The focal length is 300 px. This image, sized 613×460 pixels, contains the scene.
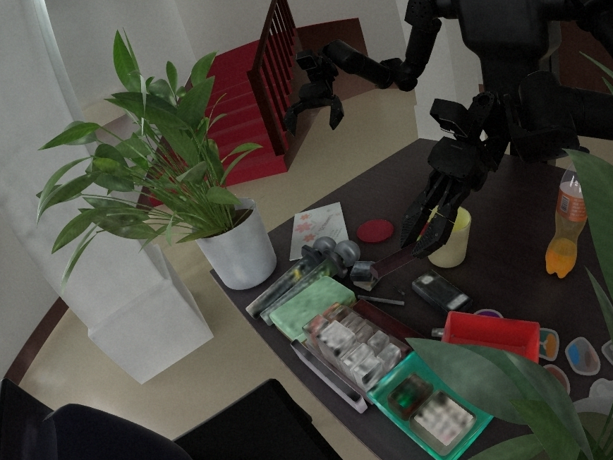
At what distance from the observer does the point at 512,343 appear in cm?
35.9

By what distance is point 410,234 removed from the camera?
43.8 cm

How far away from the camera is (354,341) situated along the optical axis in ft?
1.30

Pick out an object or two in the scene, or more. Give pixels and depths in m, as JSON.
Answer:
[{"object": "long flat pack", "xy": [345, 389], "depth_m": 0.356}, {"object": "gray ball-ended cylinder", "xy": [341, 255], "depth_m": 0.594}, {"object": "dark rectangular bar", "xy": [397, 258], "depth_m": 0.426}, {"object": "potted plant", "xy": [559, 443], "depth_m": 0.079}, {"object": "flat rounded sticker", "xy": [580, 350], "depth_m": 0.295}]

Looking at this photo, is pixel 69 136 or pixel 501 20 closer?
pixel 69 136

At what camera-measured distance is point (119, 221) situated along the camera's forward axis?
530 millimetres

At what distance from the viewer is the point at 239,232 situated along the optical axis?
22.81 inches

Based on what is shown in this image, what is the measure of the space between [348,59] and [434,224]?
0.61 meters

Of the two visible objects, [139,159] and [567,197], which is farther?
[139,159]

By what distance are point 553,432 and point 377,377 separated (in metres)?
0.30

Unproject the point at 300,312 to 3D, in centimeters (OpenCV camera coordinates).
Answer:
(-1.0, 14.5, 50.9)

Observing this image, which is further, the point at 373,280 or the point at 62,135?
the point at 373,280

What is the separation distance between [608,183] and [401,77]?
3.049 ft

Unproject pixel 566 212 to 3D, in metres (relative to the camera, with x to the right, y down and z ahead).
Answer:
(0.418, -0.031, 0.351)

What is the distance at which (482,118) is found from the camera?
0.35m

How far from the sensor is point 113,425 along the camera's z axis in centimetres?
39.6

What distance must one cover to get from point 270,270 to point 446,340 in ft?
1.35

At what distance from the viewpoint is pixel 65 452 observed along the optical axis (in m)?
0.26
